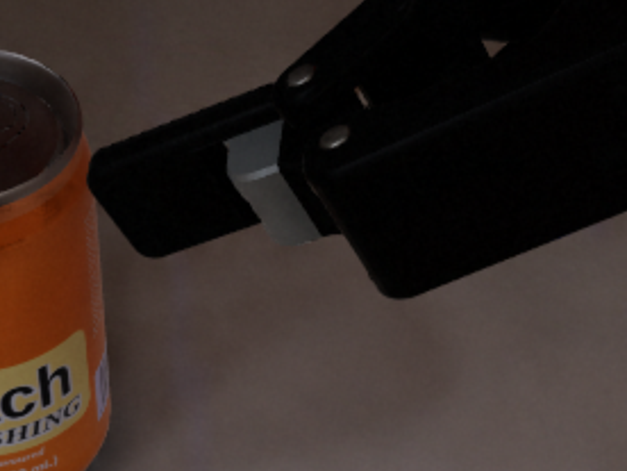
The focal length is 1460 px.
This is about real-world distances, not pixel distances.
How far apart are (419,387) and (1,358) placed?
4.95 inches

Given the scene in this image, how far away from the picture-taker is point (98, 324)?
13.14 inches

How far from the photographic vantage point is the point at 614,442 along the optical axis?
380 mm

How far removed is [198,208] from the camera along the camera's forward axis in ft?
0.808

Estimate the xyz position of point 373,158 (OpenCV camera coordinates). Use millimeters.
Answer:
(8, -11, 203)

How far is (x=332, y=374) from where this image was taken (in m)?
0.393

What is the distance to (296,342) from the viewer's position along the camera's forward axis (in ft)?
1.315

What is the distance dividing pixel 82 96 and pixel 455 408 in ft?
0.562

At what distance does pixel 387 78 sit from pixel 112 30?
281mm

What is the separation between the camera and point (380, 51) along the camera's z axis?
225 mm

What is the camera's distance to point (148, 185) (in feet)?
0.800

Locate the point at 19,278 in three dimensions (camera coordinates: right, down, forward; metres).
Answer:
(-0.060, 0.009, 0.298)

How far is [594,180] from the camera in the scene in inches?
8.13

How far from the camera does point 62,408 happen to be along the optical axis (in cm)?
33.1

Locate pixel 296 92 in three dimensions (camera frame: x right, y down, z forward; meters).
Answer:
(-0.003, -0.022, 0.223)

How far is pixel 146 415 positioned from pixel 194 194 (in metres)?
0.147

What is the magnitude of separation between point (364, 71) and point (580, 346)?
0.200 metres
